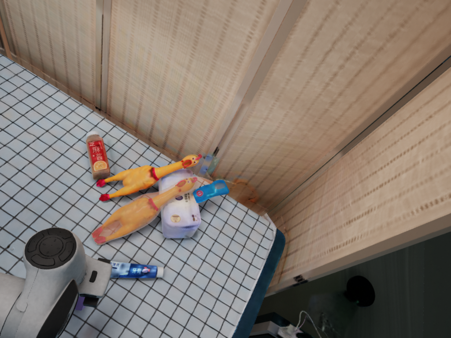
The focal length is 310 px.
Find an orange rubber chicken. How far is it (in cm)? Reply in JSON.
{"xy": [142, 180], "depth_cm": 93.7}
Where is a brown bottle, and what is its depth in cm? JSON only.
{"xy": [96, 158], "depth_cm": 96.3}
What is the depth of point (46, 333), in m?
0.447
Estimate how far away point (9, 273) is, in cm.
78.8
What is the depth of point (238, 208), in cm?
110.1
